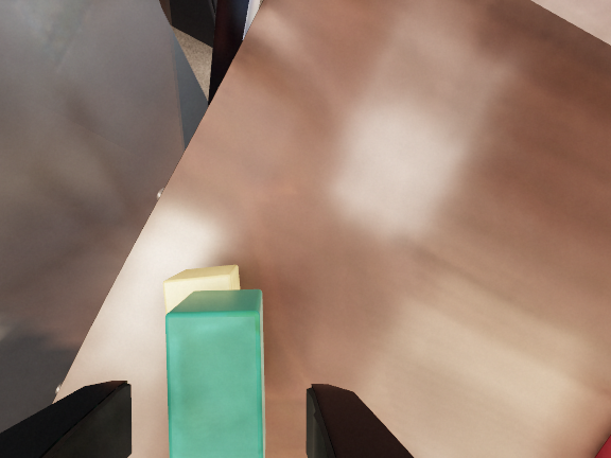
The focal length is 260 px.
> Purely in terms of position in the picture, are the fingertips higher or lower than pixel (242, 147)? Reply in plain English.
In the picture, the fingertips appear lower than pixel (242, 147).
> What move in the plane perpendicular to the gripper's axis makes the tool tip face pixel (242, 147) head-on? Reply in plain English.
It needs 0 mm to the right and 95 mm up.
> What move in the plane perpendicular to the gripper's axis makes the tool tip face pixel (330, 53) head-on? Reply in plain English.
It needs 46 mm to the right and 144 mm up.
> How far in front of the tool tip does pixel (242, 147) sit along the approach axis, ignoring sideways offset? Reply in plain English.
That'd be 59 mm.
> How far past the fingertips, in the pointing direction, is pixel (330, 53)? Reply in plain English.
Something like 59 mm.
